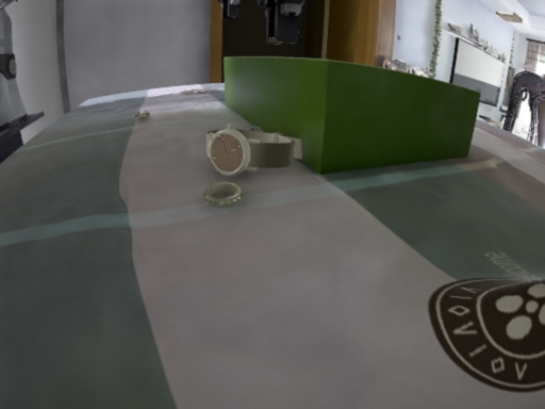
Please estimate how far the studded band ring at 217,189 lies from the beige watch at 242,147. Approx. 30 mm
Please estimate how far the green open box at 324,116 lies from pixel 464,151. Approx. 195 mm
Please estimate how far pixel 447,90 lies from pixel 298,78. Approx. 137 mm
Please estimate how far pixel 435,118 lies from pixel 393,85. Approx. 67 mm
